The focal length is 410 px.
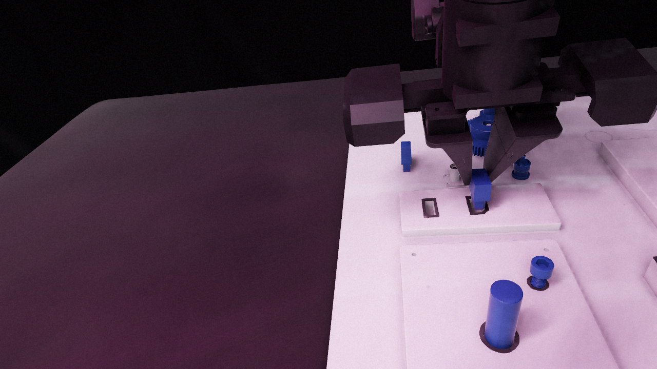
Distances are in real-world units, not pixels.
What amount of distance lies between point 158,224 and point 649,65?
0.40 metres

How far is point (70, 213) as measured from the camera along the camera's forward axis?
437mm

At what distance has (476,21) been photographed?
0.696 feet

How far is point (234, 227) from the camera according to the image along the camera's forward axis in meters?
0.38

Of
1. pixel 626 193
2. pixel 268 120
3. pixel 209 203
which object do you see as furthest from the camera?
pixel 268 120

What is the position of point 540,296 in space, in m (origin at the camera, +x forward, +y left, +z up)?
(0.255, -0.133, -0.071)

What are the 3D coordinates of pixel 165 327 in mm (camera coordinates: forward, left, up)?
(298, 120, -105)

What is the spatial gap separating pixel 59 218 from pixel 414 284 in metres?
0.38

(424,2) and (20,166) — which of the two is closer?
(424,2)

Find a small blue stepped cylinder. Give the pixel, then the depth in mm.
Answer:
(519,171), 355 mm

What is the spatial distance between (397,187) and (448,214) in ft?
0.21

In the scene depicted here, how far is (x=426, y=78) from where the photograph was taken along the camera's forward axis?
1.873 ft

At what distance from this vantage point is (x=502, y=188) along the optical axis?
0.34 m

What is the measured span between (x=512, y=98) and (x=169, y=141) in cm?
43.7

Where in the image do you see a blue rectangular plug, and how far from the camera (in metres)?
(482, 189), 0.307 metres

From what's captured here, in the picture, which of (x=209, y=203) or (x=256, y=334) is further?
(x=209, y=203)

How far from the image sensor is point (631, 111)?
238 millimetres

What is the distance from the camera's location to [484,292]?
26.4 centimetres

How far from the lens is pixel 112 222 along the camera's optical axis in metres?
0.41
